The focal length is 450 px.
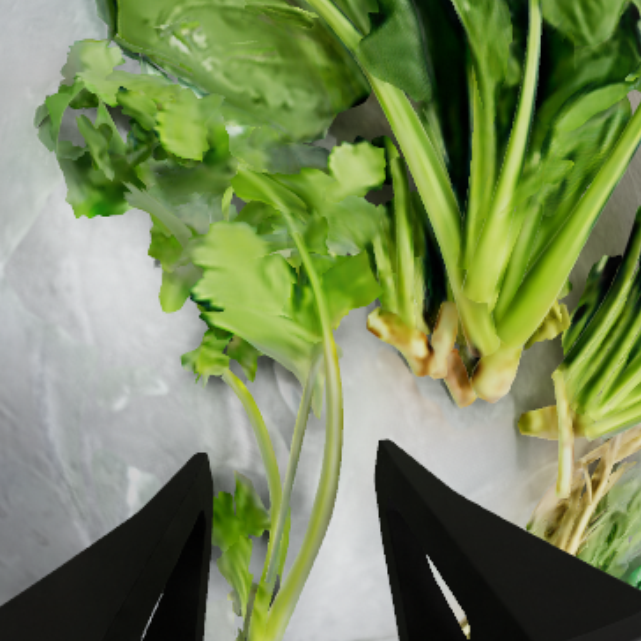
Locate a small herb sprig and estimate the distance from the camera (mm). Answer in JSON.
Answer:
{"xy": [268, 293], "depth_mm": 111}

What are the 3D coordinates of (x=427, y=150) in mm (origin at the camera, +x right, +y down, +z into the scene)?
(31, -49, 123)

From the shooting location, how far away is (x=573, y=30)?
0.332 ft

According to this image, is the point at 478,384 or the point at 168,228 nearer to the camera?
the point at 168,228

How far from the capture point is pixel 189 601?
0.273 feet

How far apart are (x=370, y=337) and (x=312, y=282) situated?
1.81 inches

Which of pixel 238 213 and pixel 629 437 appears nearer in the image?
pixel 238 213

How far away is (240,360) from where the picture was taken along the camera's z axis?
131 millimetres

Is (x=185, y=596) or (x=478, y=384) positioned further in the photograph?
(x=478, y=384)

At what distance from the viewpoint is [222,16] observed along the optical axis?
4.97 inches

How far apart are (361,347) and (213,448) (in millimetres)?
59

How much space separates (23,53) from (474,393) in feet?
0.684

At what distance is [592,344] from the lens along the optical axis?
16.1cm

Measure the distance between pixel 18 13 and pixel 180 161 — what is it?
108 mm

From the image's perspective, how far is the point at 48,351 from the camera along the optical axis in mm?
117

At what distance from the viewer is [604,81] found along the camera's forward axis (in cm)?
9.6

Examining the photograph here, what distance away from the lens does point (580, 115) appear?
9.8 centimetres

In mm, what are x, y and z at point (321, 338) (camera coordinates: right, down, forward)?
(0, 5, 115)
